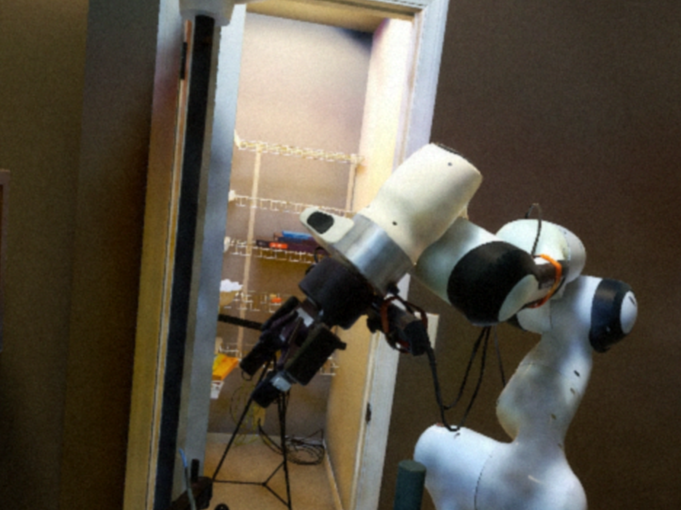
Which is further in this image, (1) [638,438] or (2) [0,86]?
(1) [638,438]

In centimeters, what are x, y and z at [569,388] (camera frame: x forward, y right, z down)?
(85.5, 36.0, 21.1)

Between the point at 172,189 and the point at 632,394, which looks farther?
the point at 632,394

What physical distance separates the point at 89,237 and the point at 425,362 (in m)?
0.994

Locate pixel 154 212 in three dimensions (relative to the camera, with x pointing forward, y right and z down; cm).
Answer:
(141.0, -48.7, -11.0)

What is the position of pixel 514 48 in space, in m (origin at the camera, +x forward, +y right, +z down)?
(1.519, 0.478, -0.567)

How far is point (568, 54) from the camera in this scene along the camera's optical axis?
5.067 ft

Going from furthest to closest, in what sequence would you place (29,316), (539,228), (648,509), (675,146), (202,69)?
(648,509) > (675,146) > (29,316) > (539,228) > (202,69)

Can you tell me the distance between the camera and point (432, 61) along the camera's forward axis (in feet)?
4.842

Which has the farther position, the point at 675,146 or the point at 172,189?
the point at 675,146

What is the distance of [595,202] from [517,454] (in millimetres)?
1073

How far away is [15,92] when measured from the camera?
0.987m

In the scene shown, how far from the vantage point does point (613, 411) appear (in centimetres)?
170.4

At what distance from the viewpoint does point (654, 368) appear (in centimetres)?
170.7

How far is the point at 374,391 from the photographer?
156.9cm

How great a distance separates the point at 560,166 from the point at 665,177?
1.101ft

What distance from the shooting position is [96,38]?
53.19 inches

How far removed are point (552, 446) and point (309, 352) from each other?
0.458m

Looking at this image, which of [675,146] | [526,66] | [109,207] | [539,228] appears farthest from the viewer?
[675,146]

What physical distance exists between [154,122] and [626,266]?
55.59 inches

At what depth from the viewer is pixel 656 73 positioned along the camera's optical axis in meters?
1.592

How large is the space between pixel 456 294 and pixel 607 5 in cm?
135.1

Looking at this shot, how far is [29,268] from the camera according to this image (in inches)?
44.21
